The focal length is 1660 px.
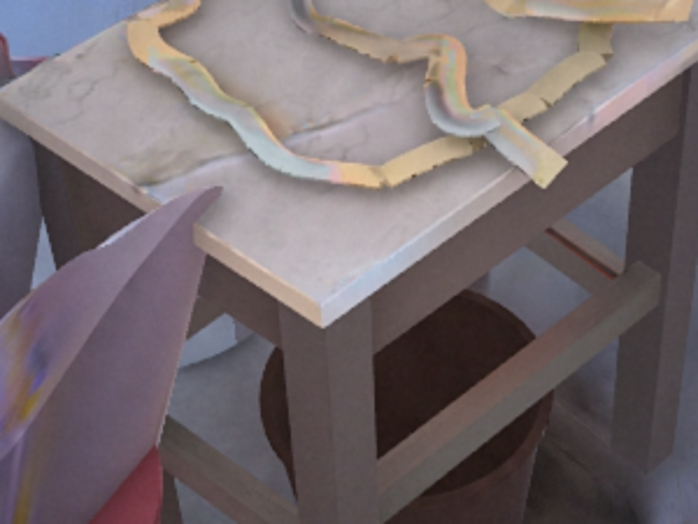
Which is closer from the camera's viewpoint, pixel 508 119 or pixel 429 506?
pixel 508 119

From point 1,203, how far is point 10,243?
0.116 feet

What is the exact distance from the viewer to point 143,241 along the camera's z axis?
33.64 inches

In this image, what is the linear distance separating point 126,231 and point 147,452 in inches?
6.12

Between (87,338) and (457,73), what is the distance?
0.834 feet

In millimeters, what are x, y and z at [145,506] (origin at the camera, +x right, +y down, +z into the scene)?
(-114, 138, 947)

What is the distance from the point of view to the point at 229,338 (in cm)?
140.4

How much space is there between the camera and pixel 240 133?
91.4 cm

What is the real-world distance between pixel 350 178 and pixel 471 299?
366 millimetres

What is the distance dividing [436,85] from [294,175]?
98mm

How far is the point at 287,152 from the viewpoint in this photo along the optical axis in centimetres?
90.0

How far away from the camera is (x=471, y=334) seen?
1.251 meters

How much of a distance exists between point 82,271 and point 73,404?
6.8 cm

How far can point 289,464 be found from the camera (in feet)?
3.725

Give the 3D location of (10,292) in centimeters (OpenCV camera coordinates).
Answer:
(-20.5, 1.9, 103.0)

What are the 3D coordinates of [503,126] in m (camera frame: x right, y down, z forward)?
(0.083, -0.073, 0.891)

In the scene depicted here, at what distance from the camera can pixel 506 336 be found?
122.3 cm

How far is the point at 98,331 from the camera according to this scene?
83.9 centimetres

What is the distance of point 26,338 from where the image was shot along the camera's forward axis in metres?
0.839
